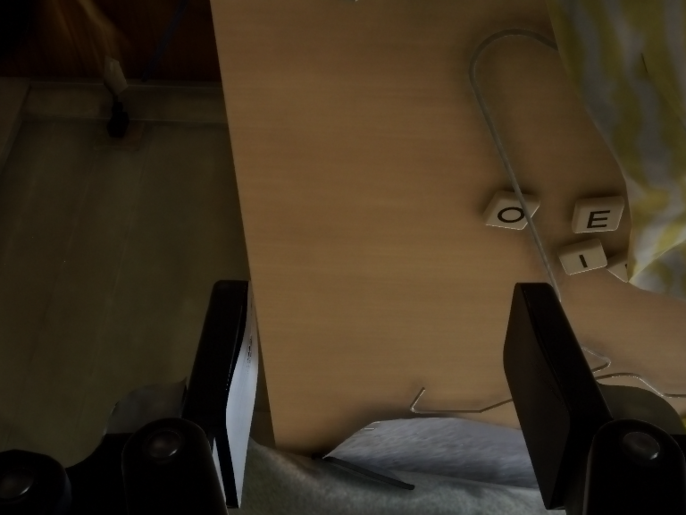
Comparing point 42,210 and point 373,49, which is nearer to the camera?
point 373,49

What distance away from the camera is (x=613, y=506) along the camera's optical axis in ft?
0.276

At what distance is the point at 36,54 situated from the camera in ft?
3.741

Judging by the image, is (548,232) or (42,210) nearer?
(548,232)

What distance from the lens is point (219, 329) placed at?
4.59 inches

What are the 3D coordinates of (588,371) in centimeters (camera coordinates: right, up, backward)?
(3.9, -1.8, -10.9)

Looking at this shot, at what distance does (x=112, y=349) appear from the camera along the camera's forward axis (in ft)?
2.964

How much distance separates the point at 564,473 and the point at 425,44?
154 millimetres

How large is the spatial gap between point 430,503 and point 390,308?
224mm

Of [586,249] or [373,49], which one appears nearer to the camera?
[373,49]

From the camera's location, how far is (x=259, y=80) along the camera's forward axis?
9.21 inches

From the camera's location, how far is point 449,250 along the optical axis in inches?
12.37

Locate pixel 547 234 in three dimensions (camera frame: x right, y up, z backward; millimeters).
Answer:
(91, 10, -303)

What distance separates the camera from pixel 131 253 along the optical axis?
99.3cm

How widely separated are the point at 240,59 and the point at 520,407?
15.2cm

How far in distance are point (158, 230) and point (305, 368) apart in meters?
0.661

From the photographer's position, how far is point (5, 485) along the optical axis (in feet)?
0.283

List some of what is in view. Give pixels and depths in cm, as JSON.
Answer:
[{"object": "thin wire", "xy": [484, 109], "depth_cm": 23.4}]
